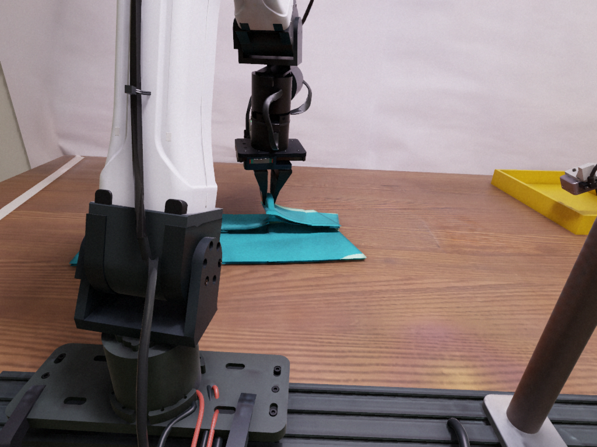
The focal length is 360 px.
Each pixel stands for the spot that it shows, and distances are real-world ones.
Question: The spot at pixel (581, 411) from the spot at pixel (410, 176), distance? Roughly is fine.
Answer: 72 cm.

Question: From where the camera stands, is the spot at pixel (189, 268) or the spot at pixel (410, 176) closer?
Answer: The spot at pixel (189, 268).

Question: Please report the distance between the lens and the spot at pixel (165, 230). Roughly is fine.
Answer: 21 cm.

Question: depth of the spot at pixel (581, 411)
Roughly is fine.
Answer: 30 cm.

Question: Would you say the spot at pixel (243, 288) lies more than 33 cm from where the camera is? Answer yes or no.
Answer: Yes.

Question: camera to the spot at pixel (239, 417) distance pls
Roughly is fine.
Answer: 25 cm.

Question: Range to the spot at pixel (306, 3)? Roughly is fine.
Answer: 83 cm.

